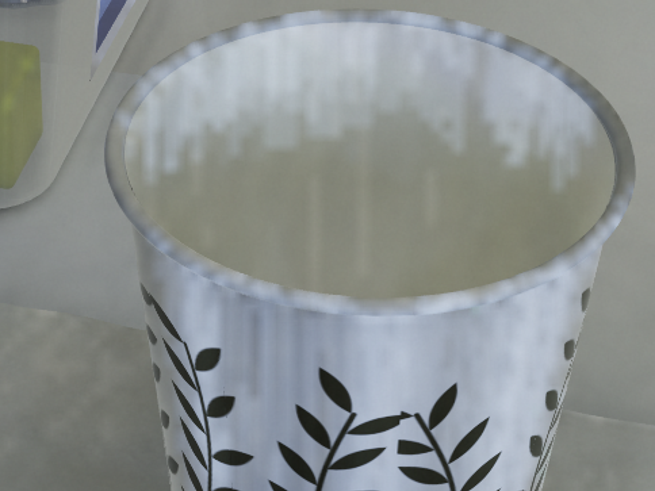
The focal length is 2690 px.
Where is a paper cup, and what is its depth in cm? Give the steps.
Position in the image: (380, 336)
Opposite edges: (146, 328), (581, 328)
Span in pixels = 581 - 146 = 435 px
Actual span ≈ 7.3 cm
Depth = focal length * actual span / span in pixels = 2690 * 7.3 / 435 = 45.1 cm
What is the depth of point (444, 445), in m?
0.444
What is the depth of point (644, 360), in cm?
59.4
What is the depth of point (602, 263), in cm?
62.2
